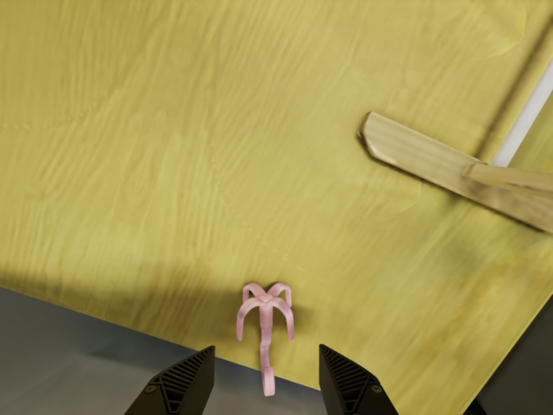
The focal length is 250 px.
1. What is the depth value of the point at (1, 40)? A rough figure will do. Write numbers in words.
Twenty-one centimetres
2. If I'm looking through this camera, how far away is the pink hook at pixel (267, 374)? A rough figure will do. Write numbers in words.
Twenty-five centimetres
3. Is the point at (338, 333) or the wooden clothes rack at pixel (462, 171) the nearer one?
The wooden clothes rack at pixel (462, 171)
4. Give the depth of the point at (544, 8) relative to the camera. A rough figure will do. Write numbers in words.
Twenty centimetres
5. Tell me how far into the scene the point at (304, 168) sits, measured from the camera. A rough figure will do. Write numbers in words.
Twenty-four centimetres
